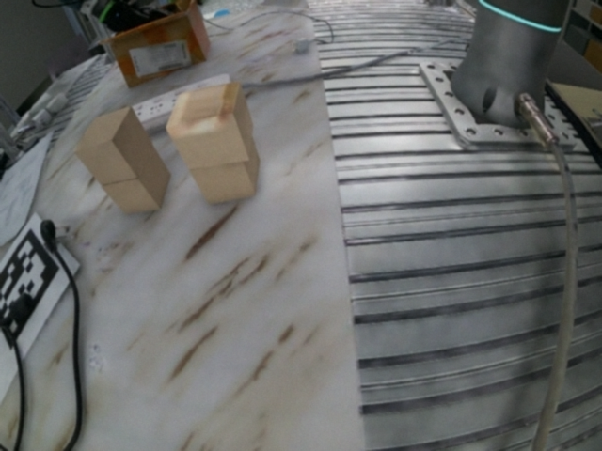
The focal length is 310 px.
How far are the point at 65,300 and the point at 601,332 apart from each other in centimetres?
63.1

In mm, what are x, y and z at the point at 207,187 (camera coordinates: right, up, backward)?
(-104, 42, -329)

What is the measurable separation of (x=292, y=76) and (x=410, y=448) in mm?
549

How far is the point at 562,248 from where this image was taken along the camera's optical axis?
260 millimetres

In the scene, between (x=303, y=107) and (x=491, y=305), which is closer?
(x=491, y=305)

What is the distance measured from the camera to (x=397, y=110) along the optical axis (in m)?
0.41

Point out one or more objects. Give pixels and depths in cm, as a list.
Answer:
- printed paper sheet (16, 194): 45.0 cm
- cardboard box (170, 36): 51.8 cm
- black power cord (48, 227): 31.9 cm
- wooden block (202, 124): 25.6 cm

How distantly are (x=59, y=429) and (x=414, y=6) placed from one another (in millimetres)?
1165

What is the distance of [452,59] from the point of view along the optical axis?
0.49m

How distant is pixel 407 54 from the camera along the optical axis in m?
0.51

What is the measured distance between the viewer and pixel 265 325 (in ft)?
0.88

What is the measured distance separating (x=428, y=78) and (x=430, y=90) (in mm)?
22

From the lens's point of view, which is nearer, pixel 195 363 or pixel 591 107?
pixel 195 363

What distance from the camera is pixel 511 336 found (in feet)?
0.77

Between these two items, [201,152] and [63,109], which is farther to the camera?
[63,109]

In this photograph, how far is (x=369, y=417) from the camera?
0.694 ft

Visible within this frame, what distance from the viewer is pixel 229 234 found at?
0.33m

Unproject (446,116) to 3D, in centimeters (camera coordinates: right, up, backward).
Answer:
(20.7, 15.6, -38.6)
